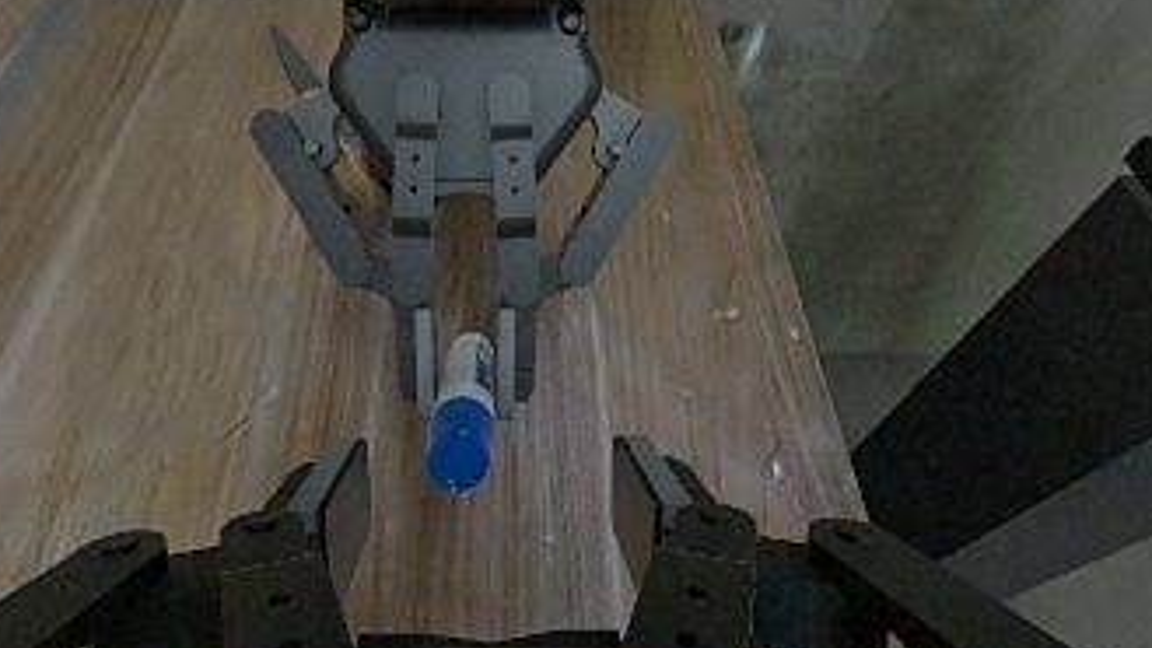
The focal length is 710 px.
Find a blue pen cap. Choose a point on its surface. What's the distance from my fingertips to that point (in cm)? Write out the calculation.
Where the fingertips would meet: at (490, 489), depth ≈ 15.0 cm
Blue pen cap: at (463, 464), depth ≈ 17.6 cm
Forward = object depth − fingertip depth = 17.6 − 15.0 = 2.6 cm
Right of the fingertips ≈ -0.7 cm
Down from the fingertips ≈ 0.1 cm
Distance = √(forward² + right² + down²) = √(2.6² + (-0.7)² + 0.1²) = 2.7 cm
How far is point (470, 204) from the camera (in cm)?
40.9
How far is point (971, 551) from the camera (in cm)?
58.8
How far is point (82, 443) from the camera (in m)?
0.319
